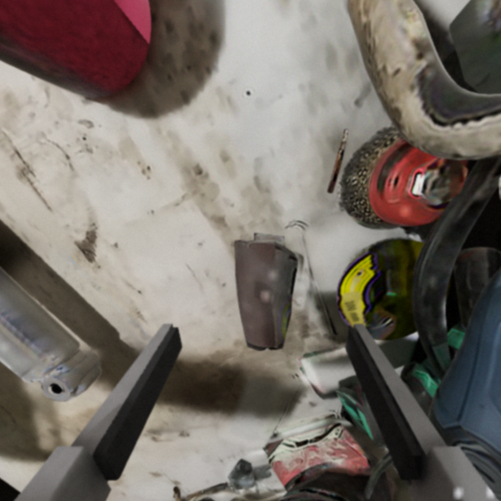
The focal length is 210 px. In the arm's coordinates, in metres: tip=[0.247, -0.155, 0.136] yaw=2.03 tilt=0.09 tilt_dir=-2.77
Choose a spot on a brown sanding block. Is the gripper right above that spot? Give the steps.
Brown sanding block: at (260, 306)
Going straight down, the gripper lands at: (264, 269)
Offset right in the image ≈ -0.003 m
Offset up in the image ≈ -0.034 m
Image right, in the arm's axes = (cos(yaw), sin(yaw)) = (cos(2.03), sin(2.03)) = (-0.443, 0.896)
Image up, in the arm's axes = (-sin(yaw), cos(yaw)) = (-0.896, -0.443)
Move = offset right · image right + offset up · image up = -0.003 · (-0.443, 0.896) + (-0.034) · (-0.896, -0.443) = (0.032, 0.012) m
Target = tip + move = (0.247, -0.155) + (0.032, 0.012) = (0.279, -0.143) m
Distance to move = √(0.032² + 0.012²) = 0.034 m
Lined up (within 0.02 m)? 0.034 ≥ 0.02, so no
